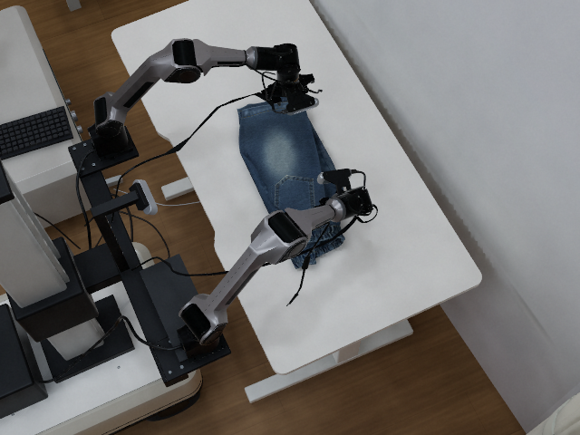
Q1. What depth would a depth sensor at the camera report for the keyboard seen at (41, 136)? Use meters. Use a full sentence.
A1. Along the camera's viewing axis, the keyboard seen at (41, 136) is 2.78m out.

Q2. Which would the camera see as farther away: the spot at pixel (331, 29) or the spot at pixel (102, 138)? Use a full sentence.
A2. As for the spot at pixel (331, 29) and the spot at pixel (102, 138), the farther away is the spot at pixel (331, 29).

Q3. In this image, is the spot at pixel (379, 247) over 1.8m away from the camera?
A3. yes

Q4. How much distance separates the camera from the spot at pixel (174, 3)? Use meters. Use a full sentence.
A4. The camera is separated from the spot at pixel (174, 3) by 3.56m.

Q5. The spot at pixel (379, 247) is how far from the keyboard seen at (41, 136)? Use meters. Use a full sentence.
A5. From the keyboard seen at (41, 136) to the spot at pixel (379, 247) it is 1.24m.

